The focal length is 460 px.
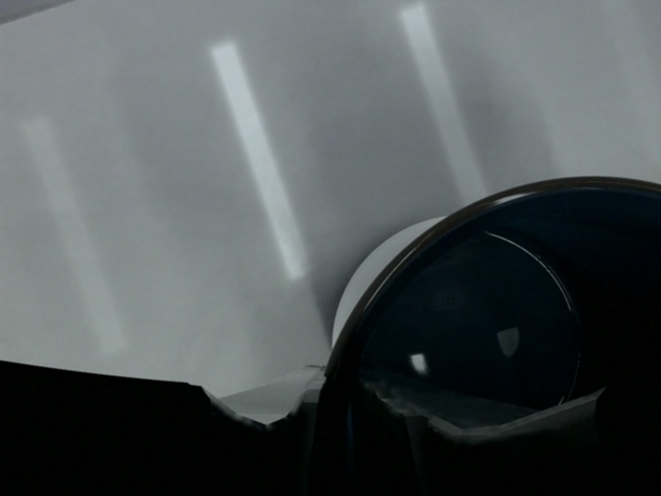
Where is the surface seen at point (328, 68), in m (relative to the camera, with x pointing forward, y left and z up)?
(0.155, 0.001, 0.060)

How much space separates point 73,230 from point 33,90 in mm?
48

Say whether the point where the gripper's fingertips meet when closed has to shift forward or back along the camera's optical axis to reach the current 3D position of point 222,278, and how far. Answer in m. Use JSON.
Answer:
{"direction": "forward", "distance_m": 0.060}

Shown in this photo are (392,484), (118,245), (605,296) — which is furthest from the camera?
(118,245)

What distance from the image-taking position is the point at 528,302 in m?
0.152

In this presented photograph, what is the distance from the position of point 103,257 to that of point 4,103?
0.061m

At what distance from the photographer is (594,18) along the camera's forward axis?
15.6cm

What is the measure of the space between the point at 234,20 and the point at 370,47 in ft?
0.152

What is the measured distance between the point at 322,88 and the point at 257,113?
0.023 metres

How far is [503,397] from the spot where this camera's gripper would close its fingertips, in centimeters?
8.4

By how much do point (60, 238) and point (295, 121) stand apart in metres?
0.088

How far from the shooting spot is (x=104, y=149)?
154 millimetres

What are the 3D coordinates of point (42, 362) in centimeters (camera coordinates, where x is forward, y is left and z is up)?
(15.5, 9.7, -3.9)

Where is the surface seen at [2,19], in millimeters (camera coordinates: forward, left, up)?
(165, 118, 82)

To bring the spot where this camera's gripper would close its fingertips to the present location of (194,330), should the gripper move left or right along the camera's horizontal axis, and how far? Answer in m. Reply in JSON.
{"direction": "left", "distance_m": 0.048}

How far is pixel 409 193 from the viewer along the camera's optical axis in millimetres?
156

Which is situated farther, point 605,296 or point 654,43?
point 654,43

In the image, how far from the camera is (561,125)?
15.7 centimetres

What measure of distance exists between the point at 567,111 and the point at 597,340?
76mm

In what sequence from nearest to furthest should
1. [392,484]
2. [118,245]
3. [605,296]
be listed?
[392,484], [605,296], [118,245]

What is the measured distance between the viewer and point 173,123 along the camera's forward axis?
0.155m

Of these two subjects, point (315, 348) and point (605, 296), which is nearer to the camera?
point (605, 296)

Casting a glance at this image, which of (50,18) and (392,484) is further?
(50,18)

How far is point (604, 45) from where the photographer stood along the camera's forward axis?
156 mm

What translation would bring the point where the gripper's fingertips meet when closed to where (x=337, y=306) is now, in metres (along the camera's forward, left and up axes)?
(0.061, -0.001, 0.002)

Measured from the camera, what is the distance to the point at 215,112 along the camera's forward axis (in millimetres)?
155

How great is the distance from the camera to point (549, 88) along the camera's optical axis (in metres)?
0.156
